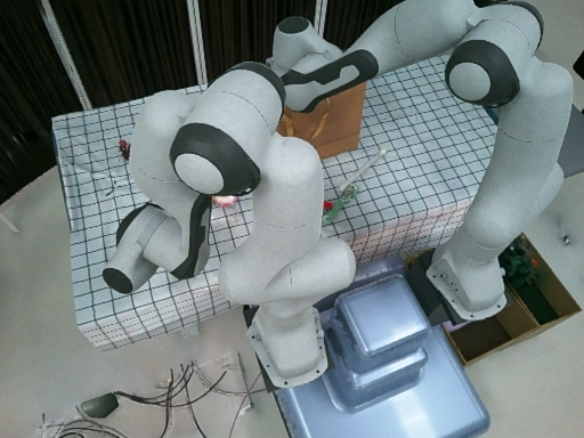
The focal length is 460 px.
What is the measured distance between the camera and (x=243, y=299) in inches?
32.44

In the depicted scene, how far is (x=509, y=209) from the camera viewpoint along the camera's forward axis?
879 millimetres

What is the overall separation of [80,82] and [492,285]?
1635 millimetres

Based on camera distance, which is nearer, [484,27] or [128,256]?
[484,27]

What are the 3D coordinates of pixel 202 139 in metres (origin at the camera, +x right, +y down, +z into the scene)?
(-0.107, -0.094, 0.553)

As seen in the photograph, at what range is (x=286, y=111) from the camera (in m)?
1.180

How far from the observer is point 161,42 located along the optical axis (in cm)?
168.0

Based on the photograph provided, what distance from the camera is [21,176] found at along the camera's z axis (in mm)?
1866

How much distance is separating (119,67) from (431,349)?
152.1cm

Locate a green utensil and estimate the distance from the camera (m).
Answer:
(334, 210), 1.342 m

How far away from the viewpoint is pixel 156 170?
68.7cm

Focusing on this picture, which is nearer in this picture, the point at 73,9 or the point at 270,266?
the point at 270,266

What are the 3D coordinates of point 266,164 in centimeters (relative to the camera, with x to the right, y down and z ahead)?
(-3.4, -7.2, 61.8)

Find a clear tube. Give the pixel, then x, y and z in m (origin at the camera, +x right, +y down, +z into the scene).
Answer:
[349, 180], at (0.171, -0.114, 1.382)

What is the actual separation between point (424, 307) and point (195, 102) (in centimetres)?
97.8

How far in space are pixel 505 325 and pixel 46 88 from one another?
1904 mm

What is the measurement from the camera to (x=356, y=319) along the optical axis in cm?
116.9

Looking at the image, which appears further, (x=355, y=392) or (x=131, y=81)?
(x=131, y=81)

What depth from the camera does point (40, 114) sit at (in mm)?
1738
